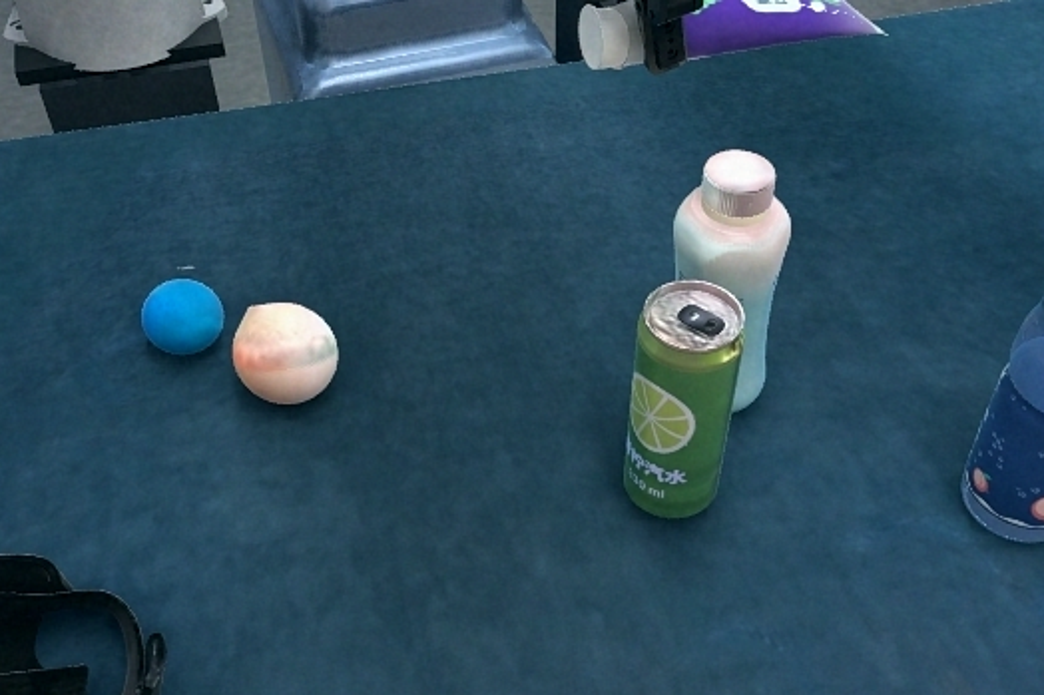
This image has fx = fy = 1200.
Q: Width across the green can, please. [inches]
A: ~2.1 inches
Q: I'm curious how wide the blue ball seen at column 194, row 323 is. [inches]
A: ~1.9 inches
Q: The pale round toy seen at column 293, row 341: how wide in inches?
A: ~2.5 inches
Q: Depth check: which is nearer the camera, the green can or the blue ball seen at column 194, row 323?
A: The green can
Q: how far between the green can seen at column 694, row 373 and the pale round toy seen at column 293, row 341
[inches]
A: ~10.0 inches
